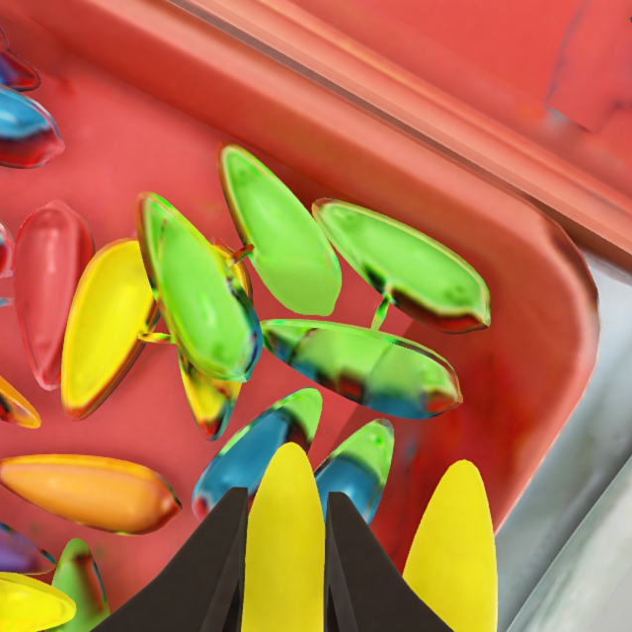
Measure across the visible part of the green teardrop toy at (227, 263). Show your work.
Physical span ~ 4.5 cm
Endpoints: (159, 309), (306, 211)
Apparent span = sqrt((306 - 159)**2 + (309 - 211)**2) = 177 px
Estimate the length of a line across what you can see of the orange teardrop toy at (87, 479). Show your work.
Physical span ~ 1.9 cm
Endpoints: (78, 524), (93, 456)
Apparent span = sqrt((93 - 78)**2 + (524 - 456)**2) = 70 px
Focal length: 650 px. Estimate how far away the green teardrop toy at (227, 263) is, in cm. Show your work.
Distance from the camera = focal length * physical span / apparent span = 650 * 4.5 / 177 = 16.5 cm
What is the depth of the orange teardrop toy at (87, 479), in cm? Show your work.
Distance from the camera = focal length * physical span / apparent span = 650 * 1.9 / 70 = 17.6 cm
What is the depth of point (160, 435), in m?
0.185
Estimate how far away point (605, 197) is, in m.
0.130
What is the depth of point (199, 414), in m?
0.171
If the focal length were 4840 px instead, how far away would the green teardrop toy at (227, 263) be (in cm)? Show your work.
Distance from the camera = focal length * physical span / apparent span = 4840 * 4.5 / 177 = 123.1 cm
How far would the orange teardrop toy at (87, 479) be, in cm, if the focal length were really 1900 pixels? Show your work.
Distance from the camera = focal length * physical span / apparent span = 1900 * 1.9 / 70 = 51.6 cm
